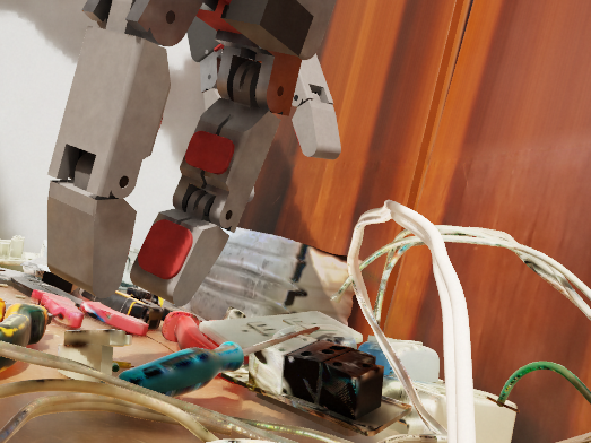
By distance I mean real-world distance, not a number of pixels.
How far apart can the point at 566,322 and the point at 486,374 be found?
3.22 inches

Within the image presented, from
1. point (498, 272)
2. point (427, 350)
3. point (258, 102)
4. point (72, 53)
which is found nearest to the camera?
point (258, 102)

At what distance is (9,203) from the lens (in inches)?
35.44

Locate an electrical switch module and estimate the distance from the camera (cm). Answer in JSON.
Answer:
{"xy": [288, 378], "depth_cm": 39.1}

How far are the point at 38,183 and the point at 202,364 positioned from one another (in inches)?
26.12

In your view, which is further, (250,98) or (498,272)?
(498,272)

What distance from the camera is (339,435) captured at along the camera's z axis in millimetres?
377

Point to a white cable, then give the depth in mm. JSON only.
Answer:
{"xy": [409, 437], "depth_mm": 280}

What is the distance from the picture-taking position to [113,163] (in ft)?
0.996

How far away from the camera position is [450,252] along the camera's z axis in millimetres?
628

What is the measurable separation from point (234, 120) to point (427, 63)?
0.385 m

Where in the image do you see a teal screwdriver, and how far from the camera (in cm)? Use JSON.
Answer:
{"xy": [187, 368], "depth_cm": 33.4}

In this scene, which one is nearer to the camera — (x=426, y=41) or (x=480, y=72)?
(x=480, y=72)

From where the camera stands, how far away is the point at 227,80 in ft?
1.304

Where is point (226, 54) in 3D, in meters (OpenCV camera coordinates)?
(-0.040, -0.097, 0.397)

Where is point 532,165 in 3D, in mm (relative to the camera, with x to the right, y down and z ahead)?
(196, -46, 575)

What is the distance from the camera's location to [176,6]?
0.307m

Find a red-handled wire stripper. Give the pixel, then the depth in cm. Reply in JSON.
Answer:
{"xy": [61, 300], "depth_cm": 53.0}

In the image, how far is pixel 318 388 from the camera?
381 mm

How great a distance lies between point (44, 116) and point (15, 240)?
223mm

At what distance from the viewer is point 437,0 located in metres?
0.727
